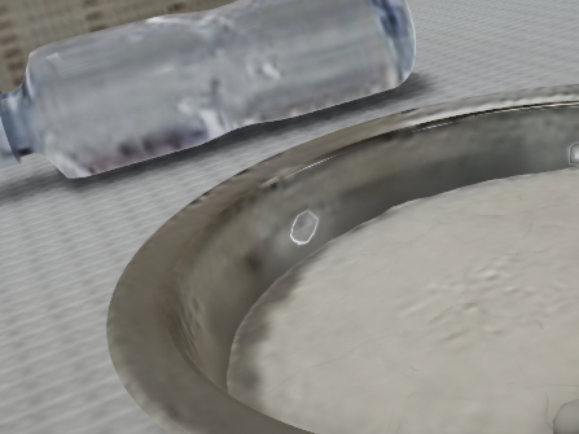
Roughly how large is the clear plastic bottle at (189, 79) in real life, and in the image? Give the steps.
Physical size ≈ 16.5 cm
Edges: (2, 126), (413, 23)
Size in the image = √((413 − 2)² + (126 − 23)²) = 424 px
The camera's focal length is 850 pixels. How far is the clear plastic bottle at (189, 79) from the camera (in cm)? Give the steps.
Distance = focal length × physical size ÷ size in the image = 850 × 16.5 ÷ 424 = 33.1 cm
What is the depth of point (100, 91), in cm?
31.9
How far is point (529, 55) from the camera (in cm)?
37.9
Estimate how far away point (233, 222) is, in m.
0.173
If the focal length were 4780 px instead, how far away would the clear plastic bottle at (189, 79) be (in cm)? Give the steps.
Distance = focal length × physical size ÷ size in the image = 4780 × 16.5 ÷ 424 = 186.0 cm
